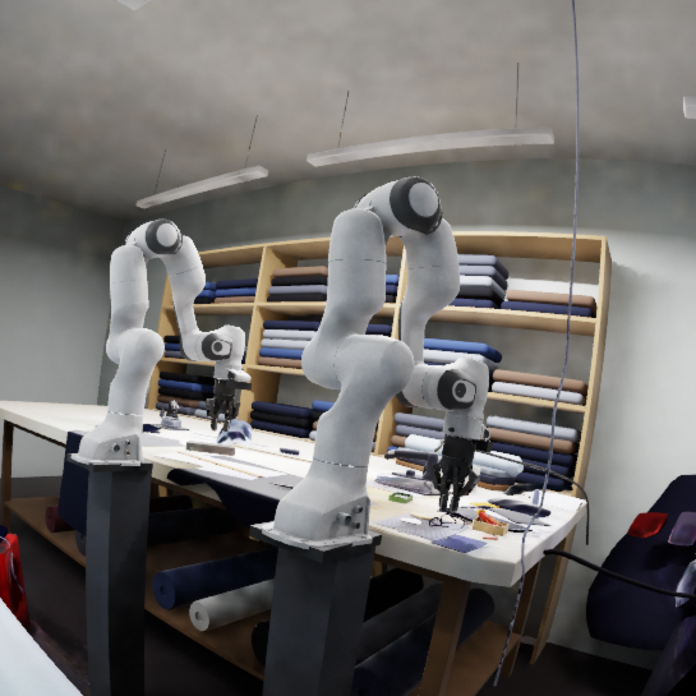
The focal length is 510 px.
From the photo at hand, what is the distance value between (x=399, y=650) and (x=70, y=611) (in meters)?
1.603

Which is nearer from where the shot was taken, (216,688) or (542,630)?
(216,688)

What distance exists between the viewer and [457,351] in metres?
2.644

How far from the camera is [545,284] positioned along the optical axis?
274.5 cm

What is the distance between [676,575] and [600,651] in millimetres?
748

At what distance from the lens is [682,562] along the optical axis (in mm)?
1809

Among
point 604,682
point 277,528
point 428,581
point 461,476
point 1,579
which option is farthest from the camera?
point 428,581

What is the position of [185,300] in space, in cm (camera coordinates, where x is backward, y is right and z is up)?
(-157.0, -50.5, 16.1)

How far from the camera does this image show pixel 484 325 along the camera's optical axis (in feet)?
9.466

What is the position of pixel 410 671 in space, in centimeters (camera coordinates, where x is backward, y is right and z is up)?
(-131.1, 19.3, -95.4)

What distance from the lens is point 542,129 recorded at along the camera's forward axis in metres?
1.899

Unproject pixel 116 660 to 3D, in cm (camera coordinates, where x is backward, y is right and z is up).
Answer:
(-125.7, -72.7, -92.8)

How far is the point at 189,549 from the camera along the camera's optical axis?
2520 mm

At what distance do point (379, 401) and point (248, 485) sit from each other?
24.11 inches

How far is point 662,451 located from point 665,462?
2.45 inches

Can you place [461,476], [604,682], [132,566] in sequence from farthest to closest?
[604,682] > [132,566] > [461,476]

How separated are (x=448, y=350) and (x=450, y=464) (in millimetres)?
1584

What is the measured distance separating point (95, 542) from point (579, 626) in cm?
241.0

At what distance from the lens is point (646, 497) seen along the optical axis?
2.243 m

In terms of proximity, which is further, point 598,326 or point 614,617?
point 598,326

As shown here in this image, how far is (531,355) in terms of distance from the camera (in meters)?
2.723

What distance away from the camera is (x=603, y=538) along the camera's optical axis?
232.0cm
